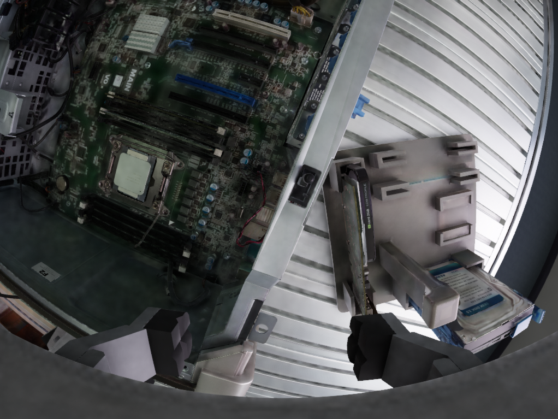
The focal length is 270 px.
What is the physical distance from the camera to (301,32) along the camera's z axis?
239 mm

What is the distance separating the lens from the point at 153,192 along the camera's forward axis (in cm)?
27.0

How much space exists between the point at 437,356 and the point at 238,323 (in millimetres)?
130

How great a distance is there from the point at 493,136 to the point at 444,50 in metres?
0.143

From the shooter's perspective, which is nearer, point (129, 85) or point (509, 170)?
point (129, 85)

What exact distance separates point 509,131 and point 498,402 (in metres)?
0.436

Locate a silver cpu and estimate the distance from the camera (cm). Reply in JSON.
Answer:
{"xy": [130, 159], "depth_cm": 25.5}

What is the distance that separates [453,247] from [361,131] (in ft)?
0.680

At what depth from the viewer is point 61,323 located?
5.64 inches

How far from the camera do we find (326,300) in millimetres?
346

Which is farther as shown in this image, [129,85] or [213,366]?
[129,85]

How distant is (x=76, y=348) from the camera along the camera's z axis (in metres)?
0.047

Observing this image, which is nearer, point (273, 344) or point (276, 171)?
point (276, 171)

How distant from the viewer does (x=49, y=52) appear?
8.37 inches

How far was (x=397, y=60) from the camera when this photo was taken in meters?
0.268

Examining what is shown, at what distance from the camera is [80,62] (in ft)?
0.797

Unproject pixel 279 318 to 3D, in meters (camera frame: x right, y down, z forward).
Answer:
(0.000, 0.146, 0.338)

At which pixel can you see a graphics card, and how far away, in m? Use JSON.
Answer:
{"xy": [356, 216], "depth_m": 0.226}

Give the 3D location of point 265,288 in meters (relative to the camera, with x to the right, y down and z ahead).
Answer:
(-0.008, 0.047, 0.154)
